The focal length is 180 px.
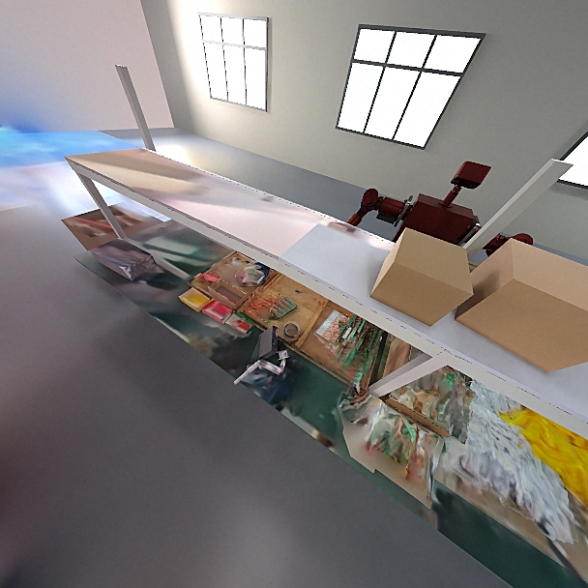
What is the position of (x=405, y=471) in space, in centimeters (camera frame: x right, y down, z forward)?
(39.8, 64.8, 65.4)

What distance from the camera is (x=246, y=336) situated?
1.007 m

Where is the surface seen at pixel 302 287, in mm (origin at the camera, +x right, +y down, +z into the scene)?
(45, -38, 1317)

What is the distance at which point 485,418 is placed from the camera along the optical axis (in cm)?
85.7

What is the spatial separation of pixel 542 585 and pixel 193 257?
2.137m

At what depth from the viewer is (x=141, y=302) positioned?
3.452 feet

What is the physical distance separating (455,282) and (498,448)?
2.938 ft

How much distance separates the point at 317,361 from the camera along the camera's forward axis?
94.5 centimetres

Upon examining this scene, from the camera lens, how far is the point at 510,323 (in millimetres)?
485

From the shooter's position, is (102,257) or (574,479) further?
(102,257)

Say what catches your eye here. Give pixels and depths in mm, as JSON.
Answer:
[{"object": "carton", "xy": [417, 283], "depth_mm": 479}]

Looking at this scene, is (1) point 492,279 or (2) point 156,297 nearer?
(1) point 492,279

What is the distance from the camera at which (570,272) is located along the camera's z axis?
1.642ft

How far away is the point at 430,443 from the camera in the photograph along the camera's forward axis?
2.274ft

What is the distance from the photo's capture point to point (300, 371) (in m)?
0.919

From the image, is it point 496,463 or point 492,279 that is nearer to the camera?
point 492,279

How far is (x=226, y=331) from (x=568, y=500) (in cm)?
160.1

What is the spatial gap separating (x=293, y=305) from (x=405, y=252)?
0.738m
